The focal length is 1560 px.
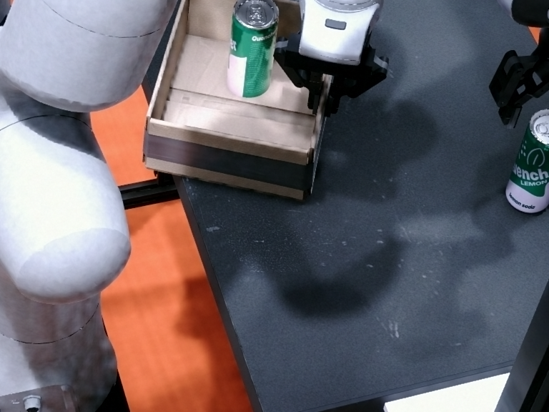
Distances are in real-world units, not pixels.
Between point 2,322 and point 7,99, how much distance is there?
0.806ft

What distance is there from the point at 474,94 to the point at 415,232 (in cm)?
22.6

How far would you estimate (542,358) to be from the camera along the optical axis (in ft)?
4.040

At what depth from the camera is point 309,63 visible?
160.5 centimetres

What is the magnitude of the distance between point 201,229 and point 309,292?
142 millimetres

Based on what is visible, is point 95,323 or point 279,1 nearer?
point 95,323

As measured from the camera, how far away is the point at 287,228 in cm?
175.3

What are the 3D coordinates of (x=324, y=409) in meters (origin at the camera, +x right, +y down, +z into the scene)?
(0.052, 0.210, 1.610)

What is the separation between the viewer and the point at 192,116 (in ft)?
5.973

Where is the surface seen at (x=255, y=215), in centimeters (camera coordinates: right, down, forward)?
(-2.1, 1.1, 175.9)

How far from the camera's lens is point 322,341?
5.477 feet

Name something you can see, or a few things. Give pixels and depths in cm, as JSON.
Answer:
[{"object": "green can", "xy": [261, 35], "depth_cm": 175.4}]

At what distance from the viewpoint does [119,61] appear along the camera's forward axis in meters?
1.118

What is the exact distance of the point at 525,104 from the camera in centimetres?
189.1

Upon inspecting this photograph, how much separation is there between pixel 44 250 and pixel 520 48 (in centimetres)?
94.2

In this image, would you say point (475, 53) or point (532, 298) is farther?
point (475, 53)

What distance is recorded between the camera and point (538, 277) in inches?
68.63

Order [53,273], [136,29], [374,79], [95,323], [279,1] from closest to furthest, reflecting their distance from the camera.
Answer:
[136,29] → [53,273] → [95,323] → [374,79] → [279,1]
